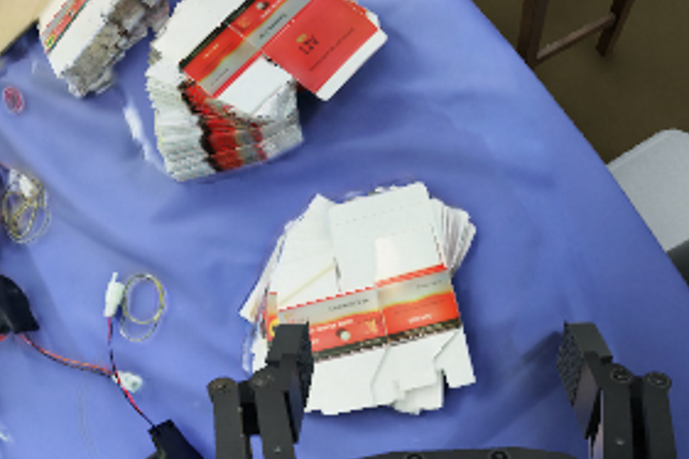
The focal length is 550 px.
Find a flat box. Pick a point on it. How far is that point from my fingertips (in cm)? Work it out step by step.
Where the fingertips would meet: at (437, 341), depth ≈ 15.7 cm
Flat box: at (354, 342), depth ≈ 40.2 cm
Forward = object depth − fingertip depth = 40.2 − 15.7 = 24.5 cm
Right of the fingertips ≈ -4.3 cm
Down from the fingertips ≈ 4.4 cm
Total distance = √(forward² + right² + down²) = √(24.5² + (-4.3)² + 4.4²) = 25.3 cm
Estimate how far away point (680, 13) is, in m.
1.225
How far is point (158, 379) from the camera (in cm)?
43.3
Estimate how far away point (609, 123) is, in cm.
119.0
